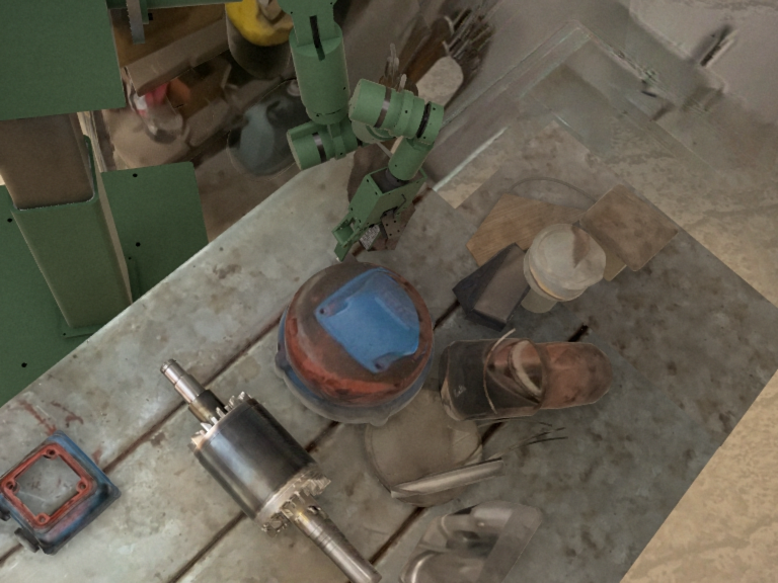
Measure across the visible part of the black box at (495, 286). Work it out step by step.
Actual size: about 10.0 cm
Edges: (480, 266), (514, 311)
Apparent size = sqrt((514 - 480)^2 + (311 - 266)^2) = 56 px
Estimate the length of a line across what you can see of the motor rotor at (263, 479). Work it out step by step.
Actual size: about 12.2 cm
Edges: (237, 504), (300, 445)
Apparent size = sqrt((300 - 237)^2 + (504 - 445)^2) = 86 px
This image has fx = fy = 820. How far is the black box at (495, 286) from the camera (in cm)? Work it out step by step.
Distance = focal length * actual size / apparent size = 820 * 10.0 / 56 = 146.4 cm
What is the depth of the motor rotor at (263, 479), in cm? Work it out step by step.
Distance = focal length * actual size / apparent size = 820 * 12.2 / 86 = 116.3 cm
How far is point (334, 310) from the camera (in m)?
1.29
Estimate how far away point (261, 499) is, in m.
1.16
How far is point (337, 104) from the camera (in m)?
1.26
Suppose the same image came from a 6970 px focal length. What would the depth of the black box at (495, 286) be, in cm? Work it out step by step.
Distance = focal length * actual size / apparent size = 6970 * 10.0 / 56 = 1244.6 cm
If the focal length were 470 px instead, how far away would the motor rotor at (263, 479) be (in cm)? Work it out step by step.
Distance = focal length * actual size / apparent size = 470 * 12.2 / 86 = 66.7 cm
